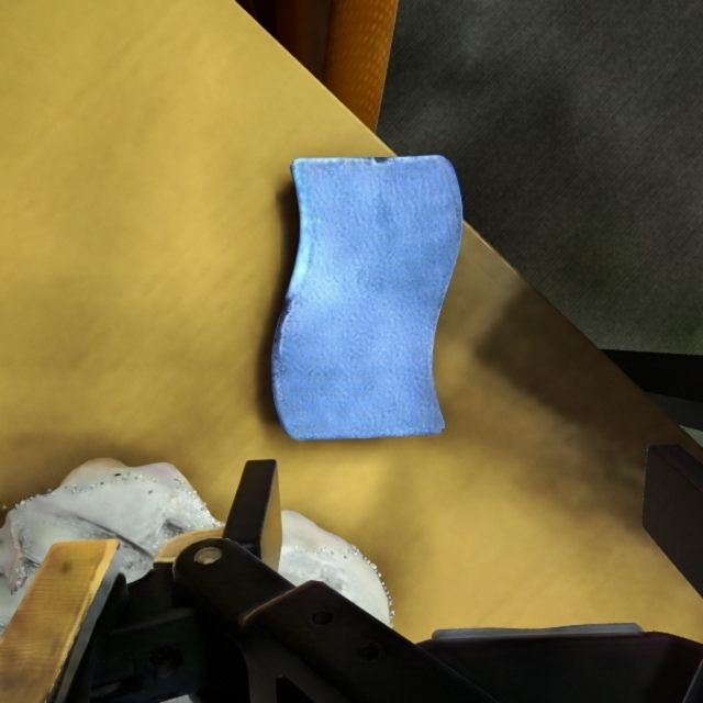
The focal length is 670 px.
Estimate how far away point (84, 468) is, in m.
0.246
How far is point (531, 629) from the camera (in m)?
0.095
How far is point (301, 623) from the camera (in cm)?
8.6
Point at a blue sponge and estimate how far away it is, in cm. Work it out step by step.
Location: (350, 253)
Edges: (353, 438), (379, 157)
Apparent size = √((379 − 353)² + (438 − 157)²) = 282 px
Real size ≈ 10.6 cm
Distance = focal length × real size ÷ apparent size = 670 × 10.6 ÷ 282 = 25.2 cm
